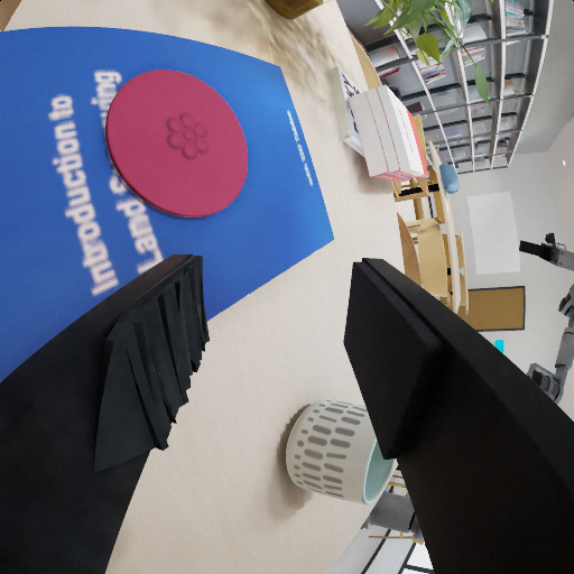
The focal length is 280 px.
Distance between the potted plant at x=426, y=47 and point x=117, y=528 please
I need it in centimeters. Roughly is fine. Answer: about 56 cm
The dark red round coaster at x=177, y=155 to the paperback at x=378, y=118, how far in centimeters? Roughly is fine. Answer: about 38 cm
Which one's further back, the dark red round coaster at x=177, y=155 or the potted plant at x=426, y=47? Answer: the potted plant
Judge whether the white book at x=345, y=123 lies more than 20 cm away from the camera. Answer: yep
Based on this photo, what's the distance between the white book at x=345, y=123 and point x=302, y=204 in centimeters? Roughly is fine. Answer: about 27 cm
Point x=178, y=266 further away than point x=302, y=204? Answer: nope
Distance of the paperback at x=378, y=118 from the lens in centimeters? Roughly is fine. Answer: about 37 cm
